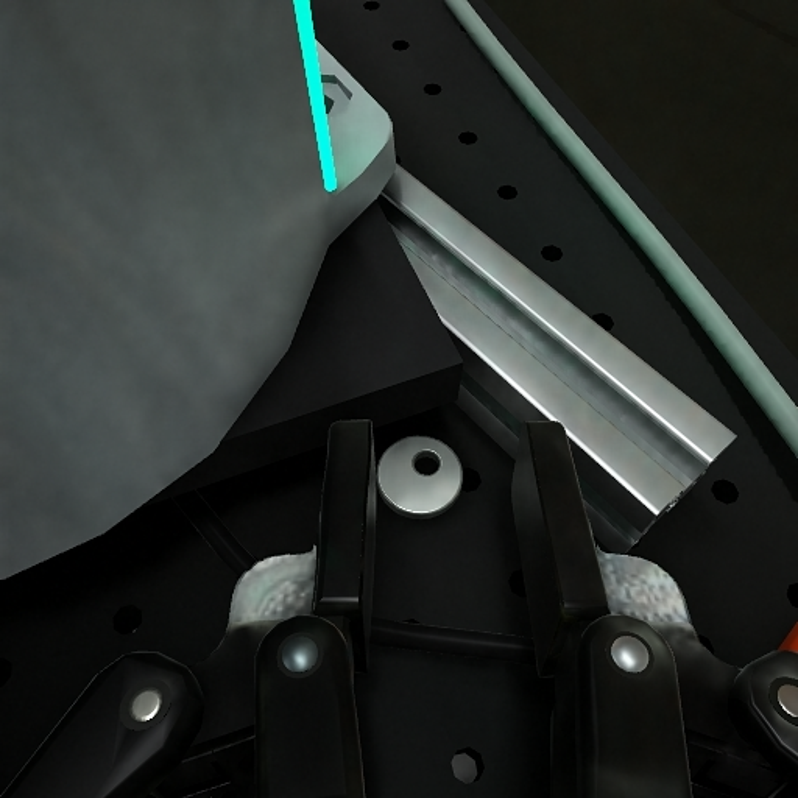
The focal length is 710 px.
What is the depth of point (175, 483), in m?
0.131
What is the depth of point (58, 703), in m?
0.135
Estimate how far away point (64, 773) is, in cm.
8.0
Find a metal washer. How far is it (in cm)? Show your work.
Location: (430, 496)
Edges: (419, 436), (419, 519)
Apparent size = 519 − 436 = 83 px
Actual size ≈ 1.9 cm
Distance from the camera = focal length × actual size ÷ apparent size = 710 × 1.9 ÷ 83 = 16.3 cm
